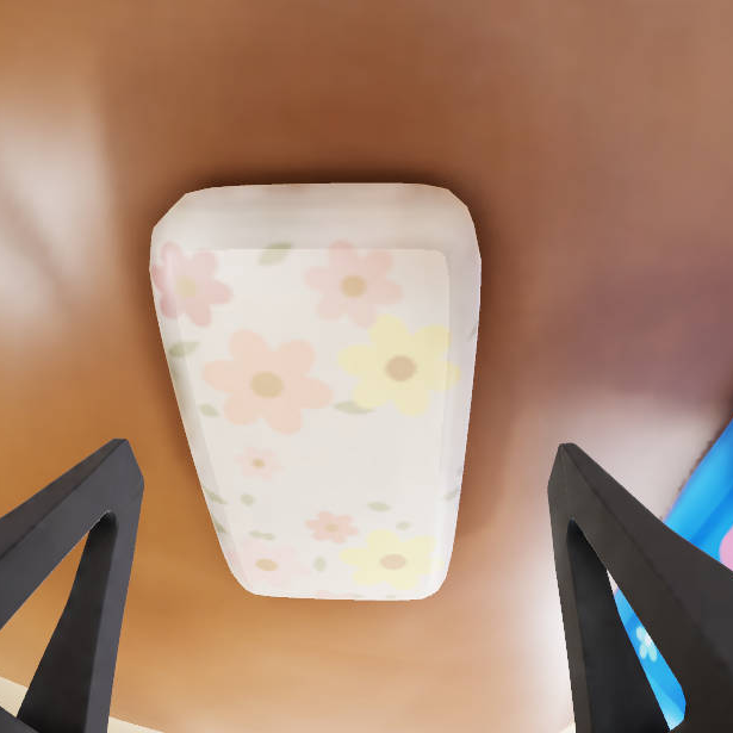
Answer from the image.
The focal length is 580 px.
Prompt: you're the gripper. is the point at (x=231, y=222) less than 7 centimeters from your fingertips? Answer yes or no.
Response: Yes.

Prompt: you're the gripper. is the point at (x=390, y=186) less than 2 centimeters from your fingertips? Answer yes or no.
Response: No.

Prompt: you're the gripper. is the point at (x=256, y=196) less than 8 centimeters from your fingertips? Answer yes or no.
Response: Yes.

